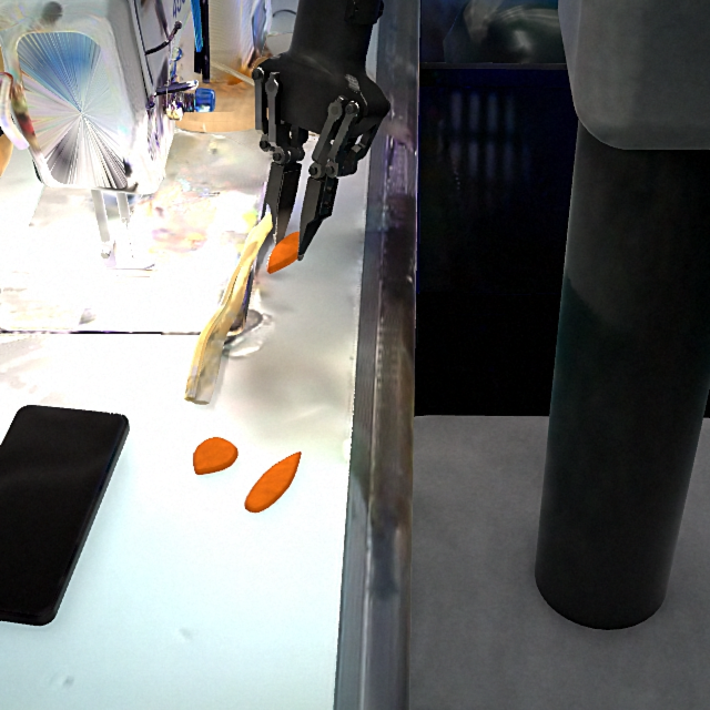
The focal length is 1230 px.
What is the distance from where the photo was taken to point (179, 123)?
41.24 inches

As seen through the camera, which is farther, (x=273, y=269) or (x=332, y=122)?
(x=273, y=269)

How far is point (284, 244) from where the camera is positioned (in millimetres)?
839

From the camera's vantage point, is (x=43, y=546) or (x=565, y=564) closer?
(x=43, y=546)

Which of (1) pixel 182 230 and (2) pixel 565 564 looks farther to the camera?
(2) pixel 565 564

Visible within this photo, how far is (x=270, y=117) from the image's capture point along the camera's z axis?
2.635 feet

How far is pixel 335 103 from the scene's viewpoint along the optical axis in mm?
772

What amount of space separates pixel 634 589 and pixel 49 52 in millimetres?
712

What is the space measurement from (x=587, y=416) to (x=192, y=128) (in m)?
0.409

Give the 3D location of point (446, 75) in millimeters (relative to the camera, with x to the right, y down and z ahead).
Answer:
(97, -295, 1302)

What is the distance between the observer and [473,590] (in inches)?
47.81

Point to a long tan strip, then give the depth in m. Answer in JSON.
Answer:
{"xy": [200, 381], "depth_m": 0.804}

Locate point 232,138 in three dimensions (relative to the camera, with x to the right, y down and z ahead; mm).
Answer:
(-103, -182, 1037)

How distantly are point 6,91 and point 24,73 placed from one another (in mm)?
16

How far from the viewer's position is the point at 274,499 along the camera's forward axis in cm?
72.6

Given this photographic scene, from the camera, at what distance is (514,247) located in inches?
57.11

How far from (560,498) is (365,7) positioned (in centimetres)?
51.4

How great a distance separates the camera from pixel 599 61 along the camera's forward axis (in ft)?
2.498
